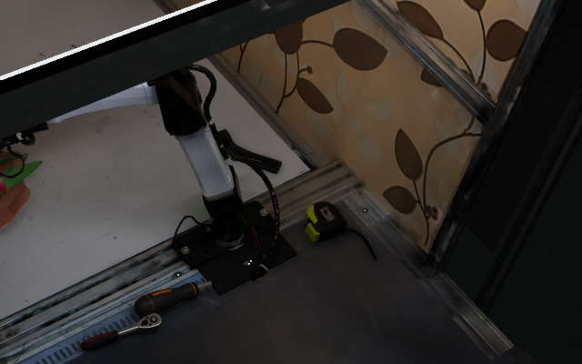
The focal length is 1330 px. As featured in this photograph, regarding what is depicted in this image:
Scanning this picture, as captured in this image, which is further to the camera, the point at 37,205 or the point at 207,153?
the point at 37,205

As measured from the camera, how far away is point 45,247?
233.6 centimetres

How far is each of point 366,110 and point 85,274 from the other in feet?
1.99

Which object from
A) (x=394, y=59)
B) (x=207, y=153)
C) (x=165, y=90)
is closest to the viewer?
(x=165, y=90)

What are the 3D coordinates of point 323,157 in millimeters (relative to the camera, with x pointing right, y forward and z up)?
(65, 2650, 48)

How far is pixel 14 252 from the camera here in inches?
91.19

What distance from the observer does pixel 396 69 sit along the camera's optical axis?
93.37 inches

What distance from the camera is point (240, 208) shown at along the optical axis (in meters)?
2.33

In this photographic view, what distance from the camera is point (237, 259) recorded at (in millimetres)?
2392

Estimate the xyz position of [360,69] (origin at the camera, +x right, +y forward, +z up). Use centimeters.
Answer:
(12.9, 245.5, 20.8)

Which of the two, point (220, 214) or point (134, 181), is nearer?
point (220, 214)

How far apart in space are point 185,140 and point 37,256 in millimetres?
370

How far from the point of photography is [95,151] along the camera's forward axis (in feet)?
8.22

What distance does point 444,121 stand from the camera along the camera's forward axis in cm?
232.0

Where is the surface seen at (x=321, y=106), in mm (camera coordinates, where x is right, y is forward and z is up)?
(60, 2598, 149)

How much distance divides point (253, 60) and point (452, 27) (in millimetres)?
621

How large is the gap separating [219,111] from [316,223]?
344mm

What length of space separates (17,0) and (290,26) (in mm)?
586

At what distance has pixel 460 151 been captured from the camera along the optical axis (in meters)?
2.32

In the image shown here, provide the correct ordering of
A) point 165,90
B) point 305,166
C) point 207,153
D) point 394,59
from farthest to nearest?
point 305,166 > point 394,59 > point 207,153 > point 165,90

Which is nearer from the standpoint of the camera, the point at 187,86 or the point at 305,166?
the point at 187,86

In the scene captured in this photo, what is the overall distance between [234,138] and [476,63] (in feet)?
1.93

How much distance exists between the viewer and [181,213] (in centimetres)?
244.7
